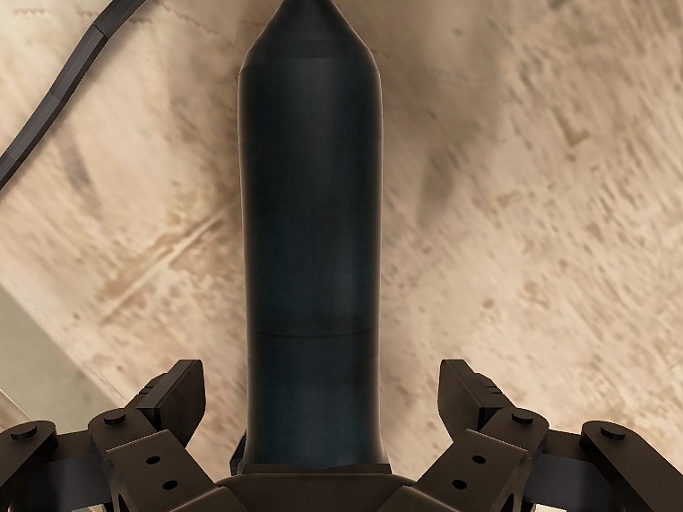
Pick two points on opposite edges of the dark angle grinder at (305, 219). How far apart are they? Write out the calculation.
Physical size ≈ 5.4 cm
Opposite edges: (242, 220), (381, 218)
Size in the image = √((381 - 242)² + (220 - 218)²) = 139 px
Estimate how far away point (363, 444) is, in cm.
16.5
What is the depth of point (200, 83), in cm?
18.5
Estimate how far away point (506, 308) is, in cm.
21.2
